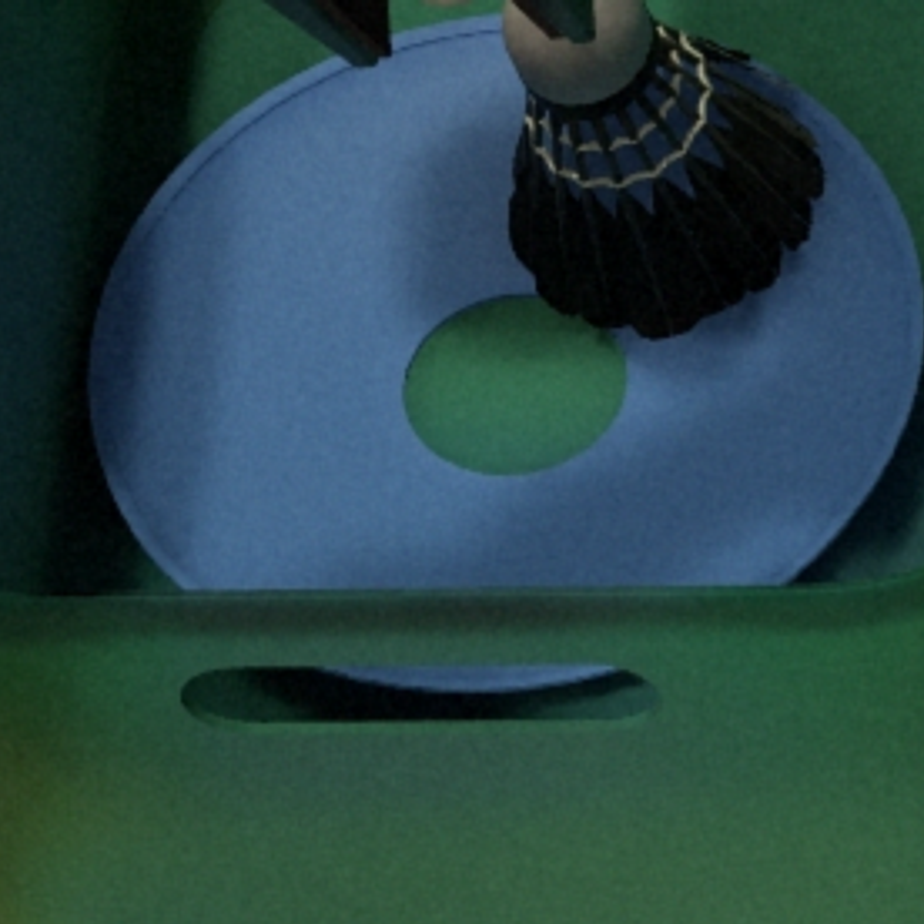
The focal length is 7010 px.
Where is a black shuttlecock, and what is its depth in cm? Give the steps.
Pixel: (644, 289)
Opposite edges: (512, 173), (819, 162)
Size in the image = √((819 − 512)² + (173 − 162)²) = 307 px
Physical size ≈ 6.0 cm
Distance = focal length × physical size ÷ size in the image = 7010 × 6.0 ÷ 307 = 137.0 cm
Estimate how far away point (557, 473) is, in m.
1.32
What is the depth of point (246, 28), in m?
1.39
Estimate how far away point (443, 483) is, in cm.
131.9
